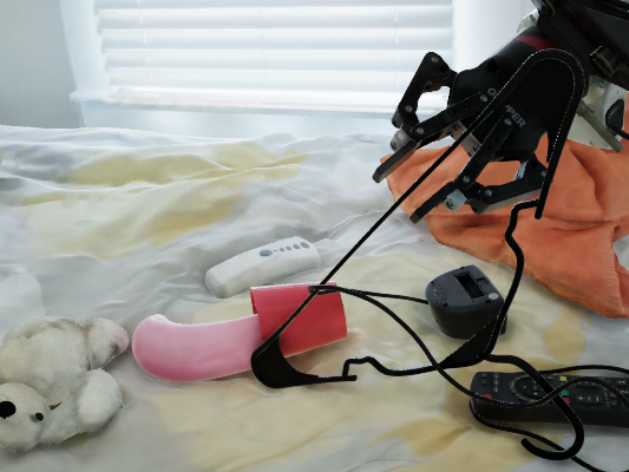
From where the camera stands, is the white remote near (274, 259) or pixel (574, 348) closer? pixel (574, 348)
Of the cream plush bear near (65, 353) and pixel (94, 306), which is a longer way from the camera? pixel (94, 306)
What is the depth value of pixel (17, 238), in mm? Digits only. 1121
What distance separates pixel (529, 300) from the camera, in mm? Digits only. 861
